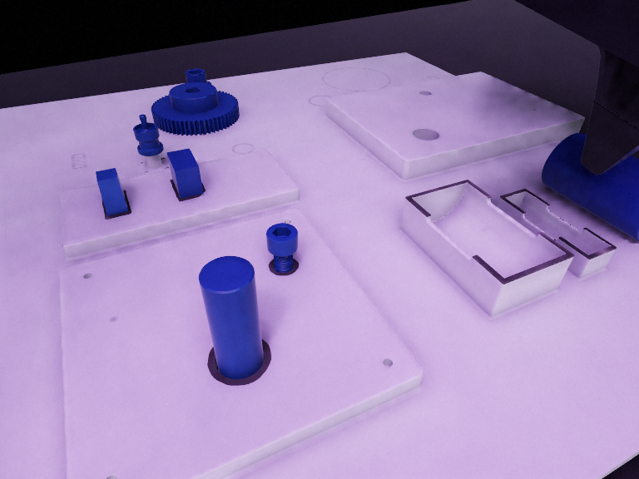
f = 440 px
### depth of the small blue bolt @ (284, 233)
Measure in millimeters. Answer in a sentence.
Its depth is about 183 millimetres.

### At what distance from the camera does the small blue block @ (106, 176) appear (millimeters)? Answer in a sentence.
The camera is 212 millimetres from the small blue block @ (106, 176).

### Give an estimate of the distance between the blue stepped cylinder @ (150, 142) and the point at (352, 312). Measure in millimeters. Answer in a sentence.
It comes to 162 millimetres.

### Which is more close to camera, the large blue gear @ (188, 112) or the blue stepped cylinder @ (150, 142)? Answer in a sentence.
I'd say the blue stepped cylinder.

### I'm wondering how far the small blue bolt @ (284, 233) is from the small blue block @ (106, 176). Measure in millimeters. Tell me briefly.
Roughly 98 millimetres.

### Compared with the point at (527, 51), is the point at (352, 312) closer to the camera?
yep

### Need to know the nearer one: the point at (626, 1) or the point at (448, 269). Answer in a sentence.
Pretty sure it's the point at (626, 1).

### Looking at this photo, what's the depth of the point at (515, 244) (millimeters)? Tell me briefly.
Roughly 202 millimetres from the viewpoint.

